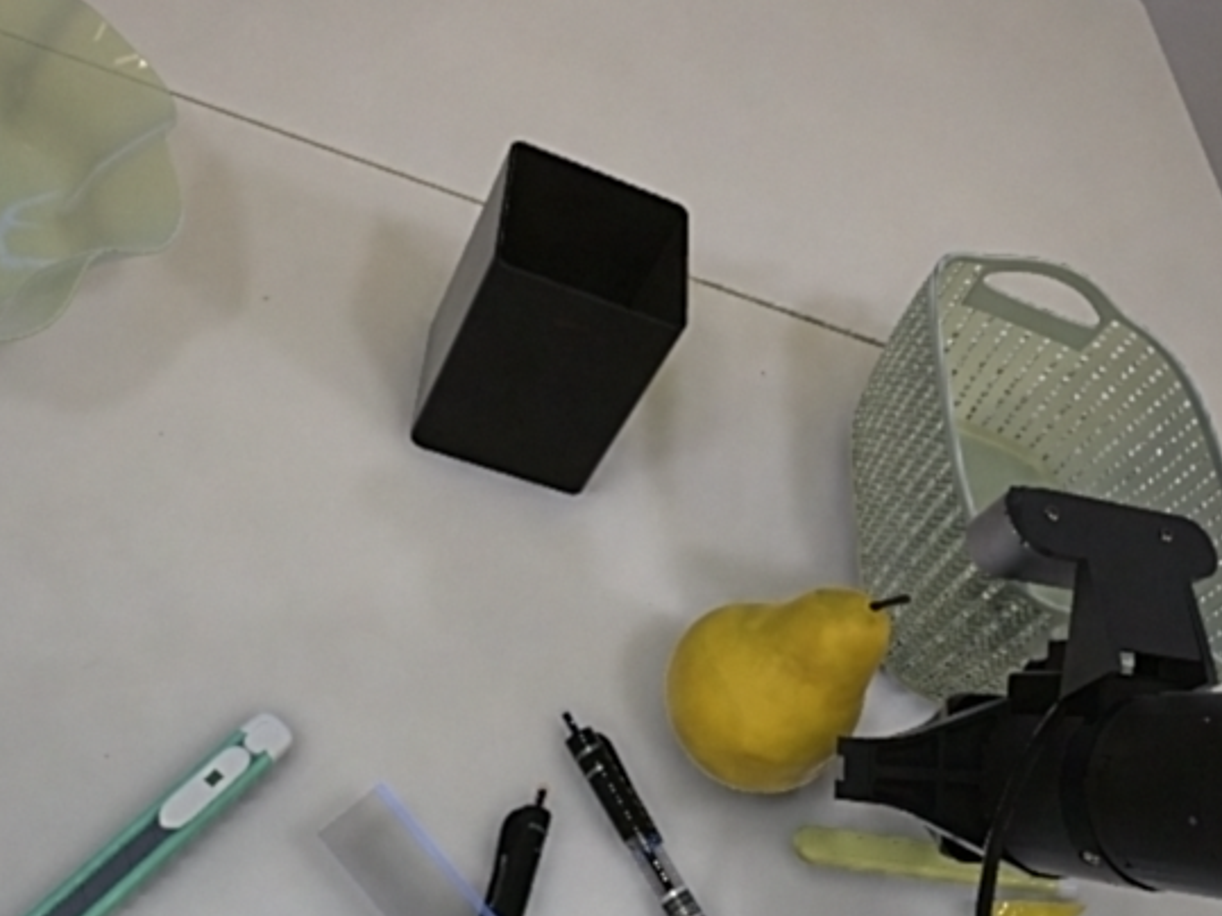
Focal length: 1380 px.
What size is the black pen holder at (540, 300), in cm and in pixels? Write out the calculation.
Actual span ≈ 12.5 cm
Edges: (499, 473), (617, 179)
Apparent span = sqrt((617 - 499)^2 + (473 - 179)^2) = 317 px
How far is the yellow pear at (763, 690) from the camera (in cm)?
49.1
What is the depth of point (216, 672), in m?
0.452
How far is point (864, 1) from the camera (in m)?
0.972
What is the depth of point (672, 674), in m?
0.498
